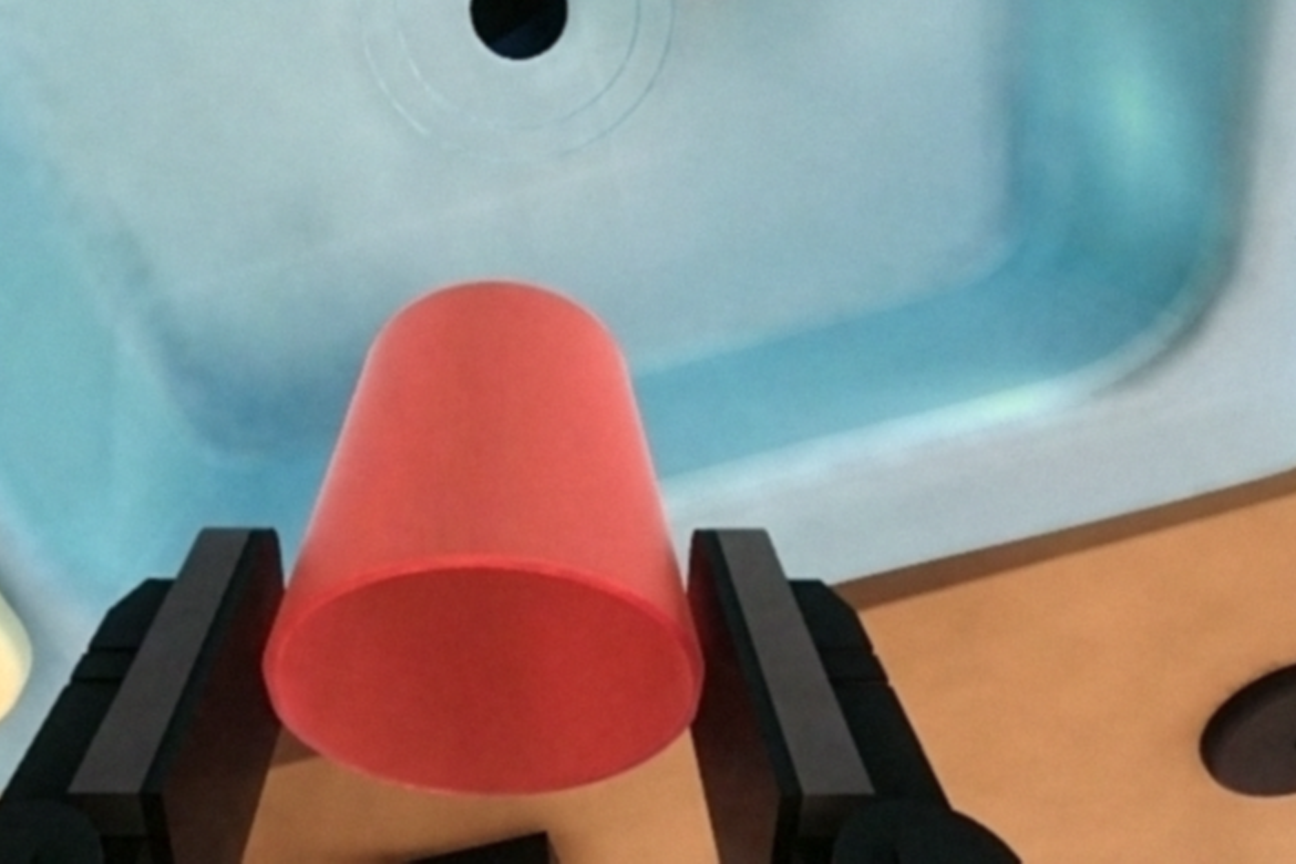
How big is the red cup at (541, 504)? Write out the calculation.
Real span ~ 5.6 cm
Opposite edges: (441, 793), (604, 326)
Span in pixels = sqrt((604 - 441)**2 + (793 - 326)**2) = 495 px
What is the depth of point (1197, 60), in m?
0.16
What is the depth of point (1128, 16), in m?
0.17
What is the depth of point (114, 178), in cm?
20.5
